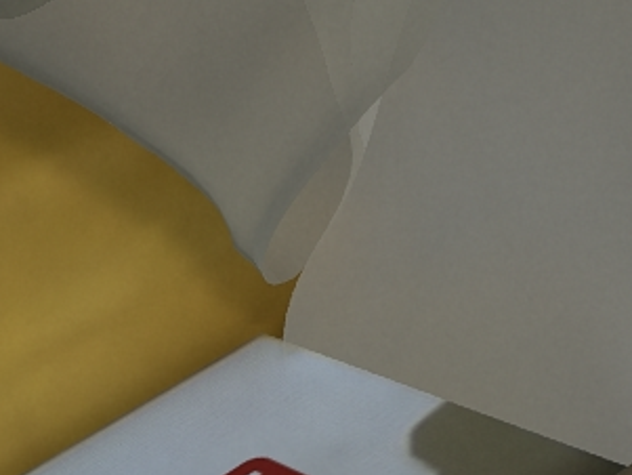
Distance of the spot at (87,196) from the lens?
Roughly 0.408m.
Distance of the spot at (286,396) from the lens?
Roughly 0.409m.
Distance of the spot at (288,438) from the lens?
Roughly 0.388m.
